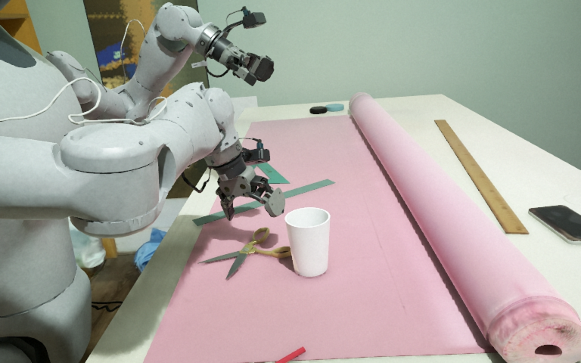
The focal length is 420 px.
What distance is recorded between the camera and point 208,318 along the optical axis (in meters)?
0.696

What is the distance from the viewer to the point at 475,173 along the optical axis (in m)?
1.194

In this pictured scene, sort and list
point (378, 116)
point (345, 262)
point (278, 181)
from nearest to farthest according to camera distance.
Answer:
point (345, 262)
point (278, 181)
point (378, 116)

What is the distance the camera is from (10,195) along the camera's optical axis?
1.402 ft

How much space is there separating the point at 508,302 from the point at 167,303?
1.791ft

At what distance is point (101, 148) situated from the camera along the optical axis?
428 millimetres

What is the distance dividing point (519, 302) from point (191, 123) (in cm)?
51.1

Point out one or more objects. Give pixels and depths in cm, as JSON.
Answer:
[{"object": "wooden yardstick", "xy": [482, 181], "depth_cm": 114.0}, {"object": "white cup", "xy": [306, 231], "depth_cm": 73.7}, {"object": "gold handled scissors", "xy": [241, 256], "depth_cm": 85.6}, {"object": "long green ruler", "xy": [315, 185], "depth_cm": 119.9}, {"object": "black phone", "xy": [557, 220], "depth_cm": 89.8}]

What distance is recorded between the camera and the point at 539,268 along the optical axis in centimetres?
76.1

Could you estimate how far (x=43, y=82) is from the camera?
66.2 cm

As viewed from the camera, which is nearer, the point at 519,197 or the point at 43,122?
the point at 43,122

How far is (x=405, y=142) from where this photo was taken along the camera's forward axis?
3.938ft

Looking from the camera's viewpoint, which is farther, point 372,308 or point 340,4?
point 340,4

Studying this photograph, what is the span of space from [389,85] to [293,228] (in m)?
1.812

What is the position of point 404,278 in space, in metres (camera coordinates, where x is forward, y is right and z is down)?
(0.759, 0.205, 0.175)

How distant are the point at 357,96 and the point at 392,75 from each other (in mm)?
501

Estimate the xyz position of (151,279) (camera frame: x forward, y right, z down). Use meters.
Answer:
(0.824, -0.272, 0.192)

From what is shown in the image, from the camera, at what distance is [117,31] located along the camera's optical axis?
88.93 inches
